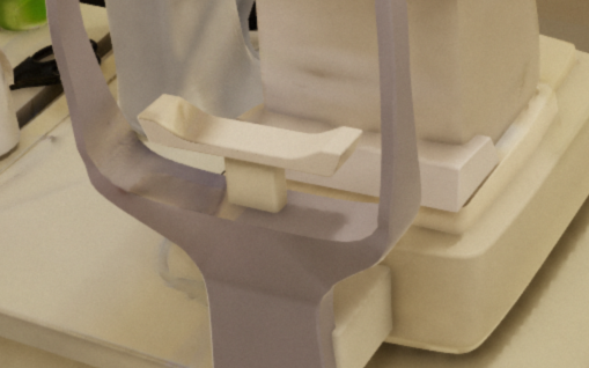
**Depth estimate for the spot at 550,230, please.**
153 cm or so.

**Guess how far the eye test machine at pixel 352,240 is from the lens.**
Looks like 127 cm.

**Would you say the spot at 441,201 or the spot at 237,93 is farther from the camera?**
Probably the spot at 237,93.

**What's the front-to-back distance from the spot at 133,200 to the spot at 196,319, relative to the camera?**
The spot at 196,319 is 22 cm farther back.

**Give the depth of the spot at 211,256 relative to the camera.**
It's roughly 136 cm from the lens.

